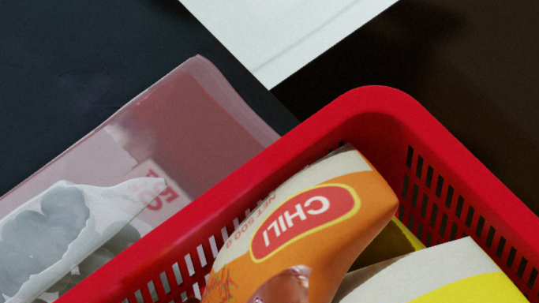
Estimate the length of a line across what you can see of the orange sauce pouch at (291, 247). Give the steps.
Actual size ~ 6.4 cm
Edges: (246, 217), (340, 281)
Apparent size = sqrt((340 - 246)**2 + (281 - 217)**2) = 114 px
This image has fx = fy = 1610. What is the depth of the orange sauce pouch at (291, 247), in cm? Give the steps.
Distance = focal length * actual size / apparent size = 1610 * 6.4 / 114 = 90.4 cm
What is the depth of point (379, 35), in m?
1.172
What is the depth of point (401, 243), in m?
0.901
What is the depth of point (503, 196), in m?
0.865
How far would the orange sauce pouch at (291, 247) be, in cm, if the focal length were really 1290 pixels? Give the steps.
Distance = focal length * actual size / apparent size = 1290 * 6.4 / 114 = 72.4 cm
